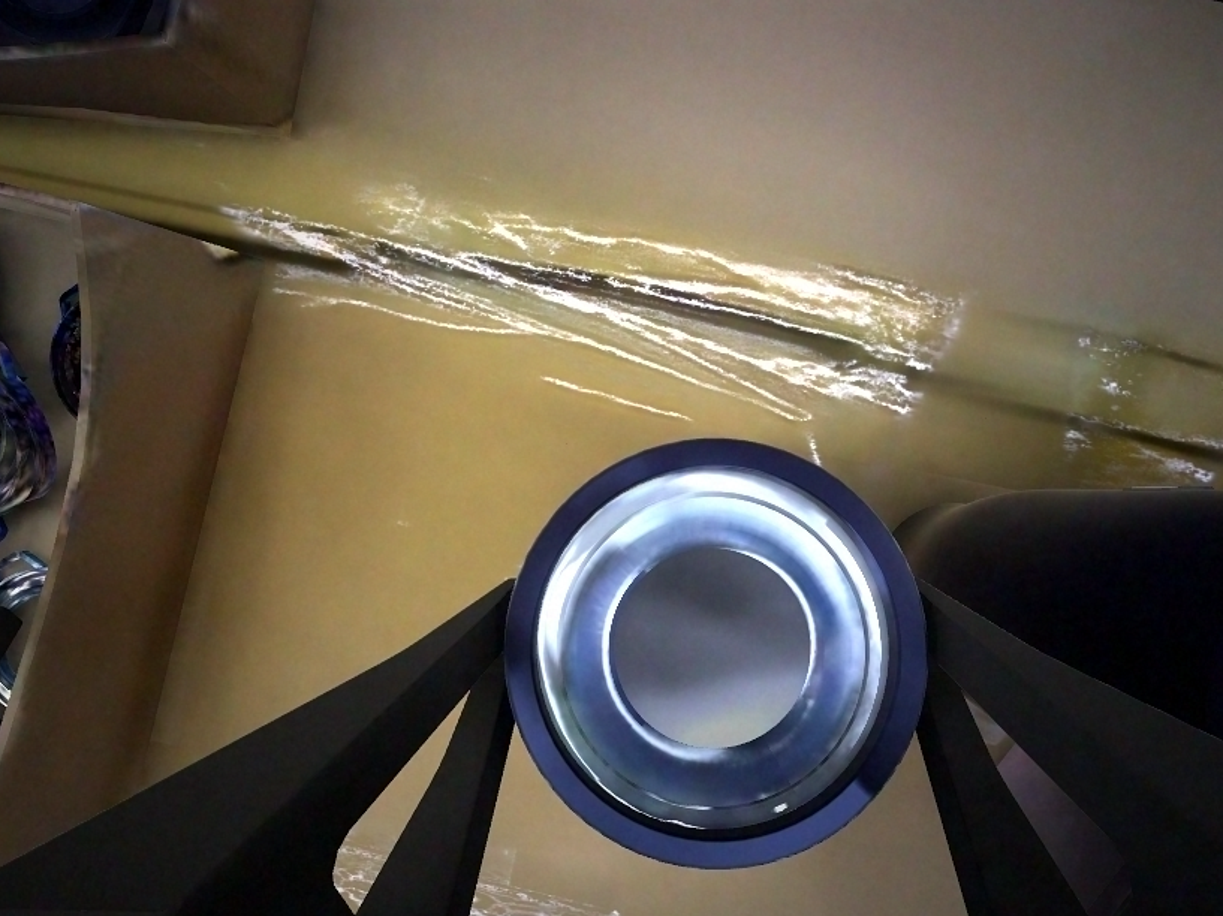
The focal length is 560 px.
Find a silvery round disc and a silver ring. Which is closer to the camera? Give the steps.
Silvery round disc: at (657, 624), depth: about 9.4 cm
Silver ring: at (15, 594), depth: about 26.7 cm
Comparison: 9.4 < 26.7
Closer to the camera: silvery round disc
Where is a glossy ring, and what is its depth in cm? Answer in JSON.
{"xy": [36, 434], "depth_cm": 24.5}
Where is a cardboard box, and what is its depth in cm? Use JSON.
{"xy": [223, 47], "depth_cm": 22.5}
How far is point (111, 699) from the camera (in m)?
0.25
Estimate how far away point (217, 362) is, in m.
0.26
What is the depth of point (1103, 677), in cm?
11.3
